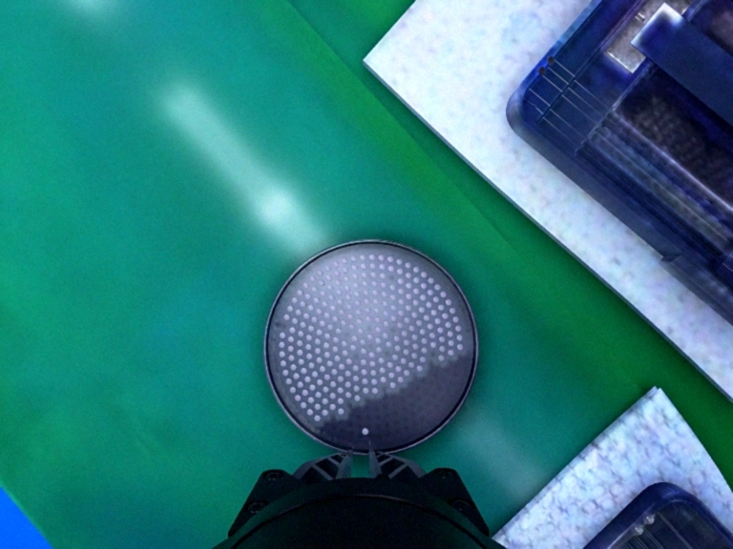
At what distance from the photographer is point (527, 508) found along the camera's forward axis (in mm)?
190

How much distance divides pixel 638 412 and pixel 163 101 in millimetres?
274

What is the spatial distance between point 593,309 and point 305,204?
0.495 feet

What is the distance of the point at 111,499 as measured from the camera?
0.630 ft

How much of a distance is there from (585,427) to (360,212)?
0.151 metres

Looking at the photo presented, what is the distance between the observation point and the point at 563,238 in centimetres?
19.5

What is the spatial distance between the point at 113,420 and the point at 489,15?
0.885 ft

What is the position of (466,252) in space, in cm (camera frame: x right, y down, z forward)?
(4.9, -1.1, 19.7)

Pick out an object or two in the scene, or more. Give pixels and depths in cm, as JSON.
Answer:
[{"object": "round grey tray", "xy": [324, 361], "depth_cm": 18.9}]

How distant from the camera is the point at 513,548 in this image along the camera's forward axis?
18.6 centimetres

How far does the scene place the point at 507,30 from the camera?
7.83 inches

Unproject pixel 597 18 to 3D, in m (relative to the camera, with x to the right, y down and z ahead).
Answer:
(0.109, -0.121, 0.190)

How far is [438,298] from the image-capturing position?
0.624 feet

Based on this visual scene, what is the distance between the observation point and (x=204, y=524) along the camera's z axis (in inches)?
7.55

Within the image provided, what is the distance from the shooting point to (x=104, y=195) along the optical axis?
0.648ft
